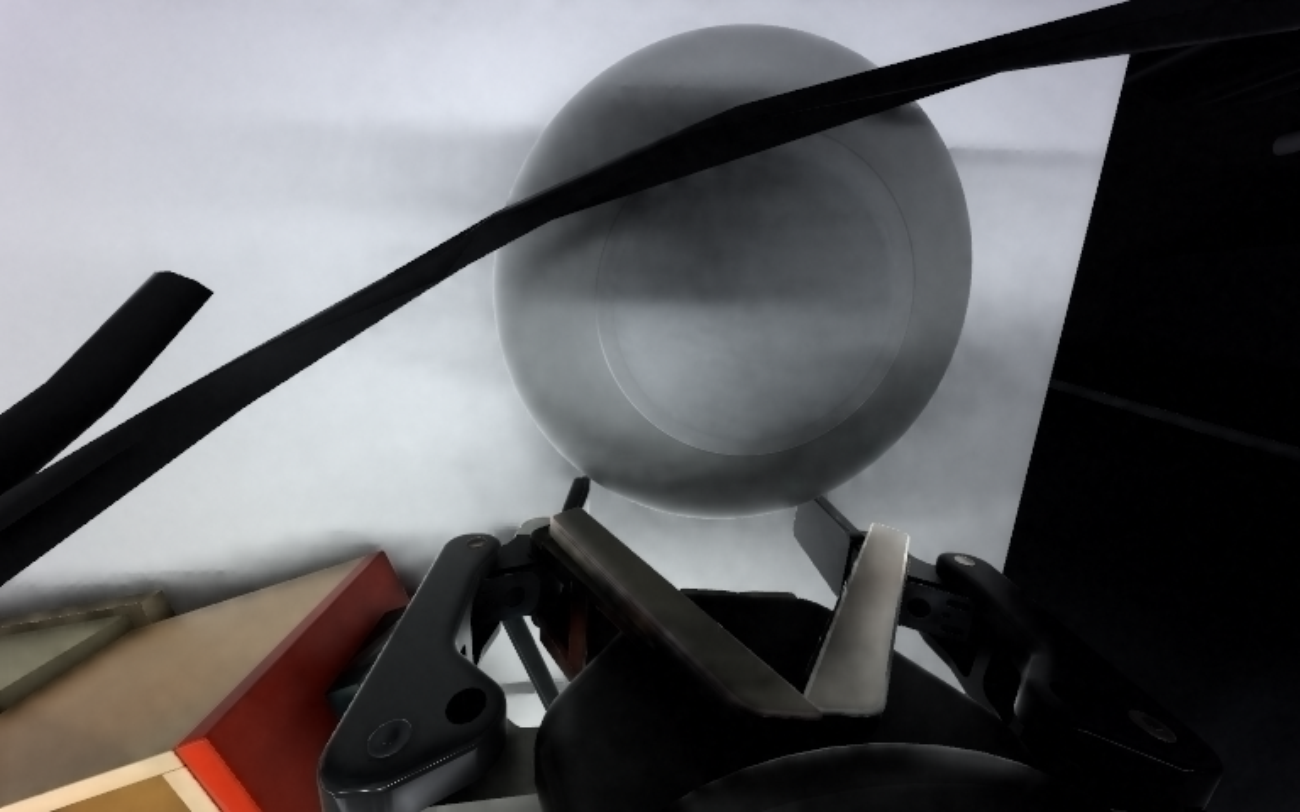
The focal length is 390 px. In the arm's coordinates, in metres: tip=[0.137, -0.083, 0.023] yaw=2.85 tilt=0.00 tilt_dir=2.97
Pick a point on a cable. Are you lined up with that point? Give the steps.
Cable: at (1184, 423)
Going straight down, the gripper lands at: (687, 478)
Gap right in the image ~ 0.381 m
Gap up in the image ~ 0.021 m
Image right, in the arm's axes = (cos(yaw), sin(yaw)) = (cos(2.85), sin(2.85)) = (-0.958, 0.287)
Image up, in the arm's axes = (-sin(yaw), cos(yaw)) = (-0.287, -0.958)
Move = gap right * image right + gap up * image up = 0.381 * (-0.958, 0.287) + 0.021 * (-0.287, -0.958) = (-0.371, 0.089) m
Goal = tip + move = (0.137, -0.083) + (-0.371, 0.089) = (-0.234, 0.006) m
Length of the move = sqrt((-0.371)**2 + 0.089**2) = 0.382 m
Lined up (within 0.02 m)? 0.382 >= 0.02, so no
